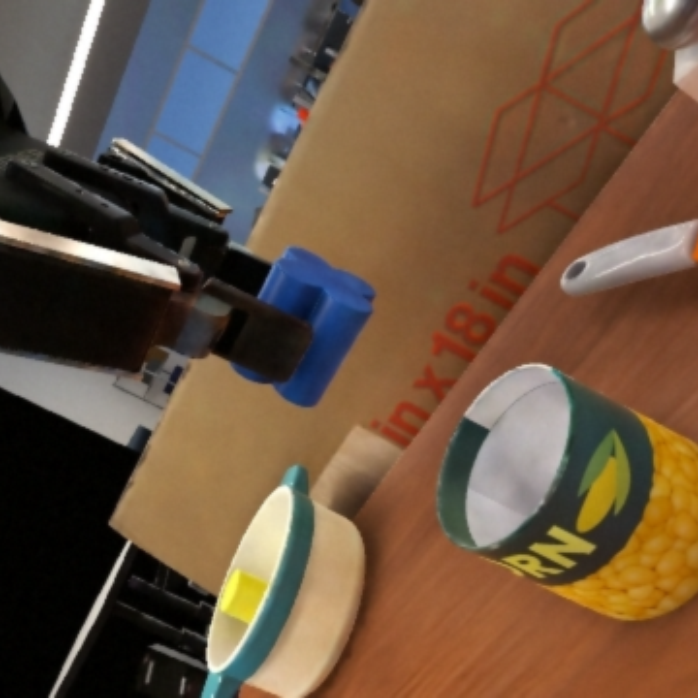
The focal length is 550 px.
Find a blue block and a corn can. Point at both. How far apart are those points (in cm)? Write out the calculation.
Blue block: at (342, 295), depth: about 17.5 cm
Corn can: at (596, 512), depth: about 14.8 cm
Offset in the image plane: about 8.9 cm
Depth offset = 17.5 - 14.8 = 2.7 cm
Straight-line distance = sqrt(offset in the image plane^2 + depth offset^2) = sqrt(8.9^2 + 2.7^2) = 9.3 cm
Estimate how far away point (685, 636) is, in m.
0.152
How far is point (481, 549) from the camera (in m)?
0.162
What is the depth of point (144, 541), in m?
0.508
